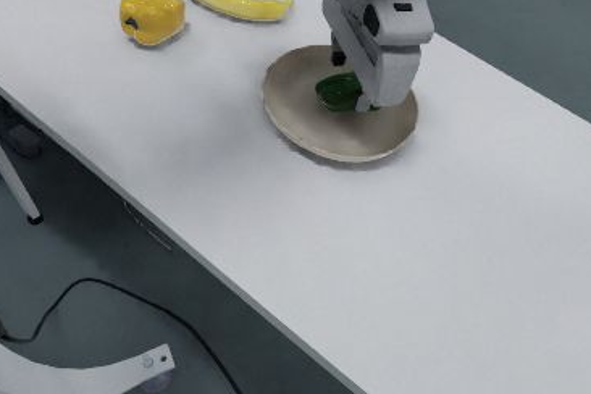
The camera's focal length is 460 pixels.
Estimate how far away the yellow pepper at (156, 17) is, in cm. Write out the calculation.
True size ≈ 9.0 cm
Endpoints: (119, 17), (185, 17)
Size in pixels = 185 − 119 = 66 px
Distance = focal length × true size / size in pixels = 460 × 9.0 / 66 = 62.7 cm
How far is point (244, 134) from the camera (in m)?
0.607
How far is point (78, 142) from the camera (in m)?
0.549
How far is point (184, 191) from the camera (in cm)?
53.8
